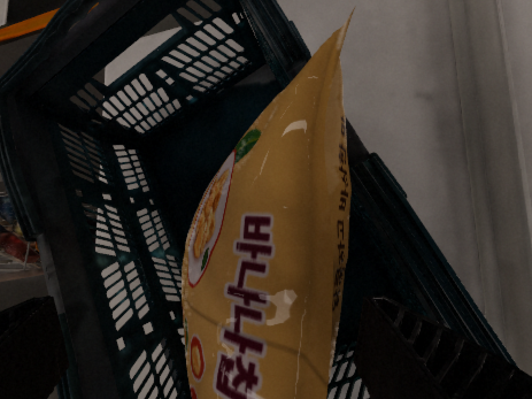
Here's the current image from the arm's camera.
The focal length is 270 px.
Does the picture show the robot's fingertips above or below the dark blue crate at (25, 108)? below
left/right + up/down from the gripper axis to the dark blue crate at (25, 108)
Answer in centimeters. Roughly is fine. left: 16, up: 6
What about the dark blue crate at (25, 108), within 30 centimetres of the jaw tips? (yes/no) yes
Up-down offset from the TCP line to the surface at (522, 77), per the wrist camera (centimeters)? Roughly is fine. up: 9
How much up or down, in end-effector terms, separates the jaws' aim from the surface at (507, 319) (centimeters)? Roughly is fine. down: 9
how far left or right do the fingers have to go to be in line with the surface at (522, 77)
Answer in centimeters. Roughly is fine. right: 24
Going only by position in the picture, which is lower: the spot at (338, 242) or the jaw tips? the jaw tips
